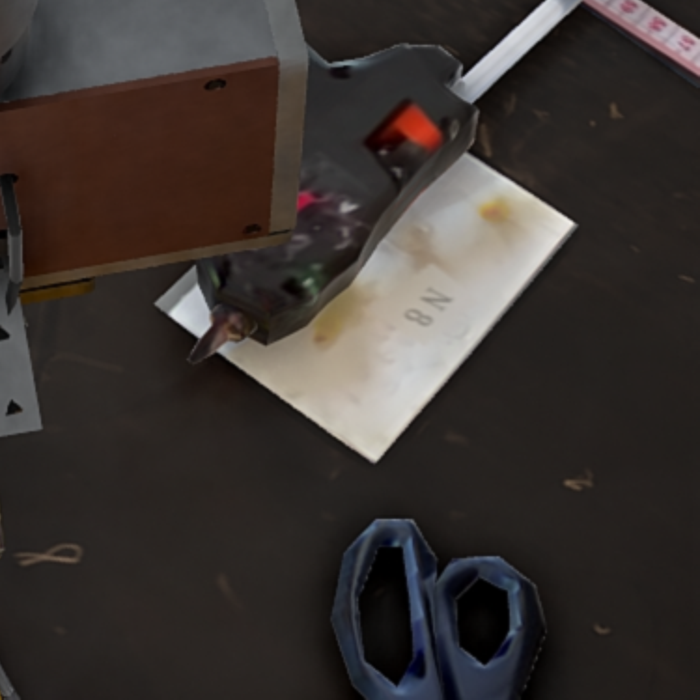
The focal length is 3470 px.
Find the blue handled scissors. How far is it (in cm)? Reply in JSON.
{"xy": [430, 674], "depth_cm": 88.9}
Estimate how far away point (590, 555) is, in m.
0.916
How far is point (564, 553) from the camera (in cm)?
91.6
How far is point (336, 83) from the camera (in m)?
0.964
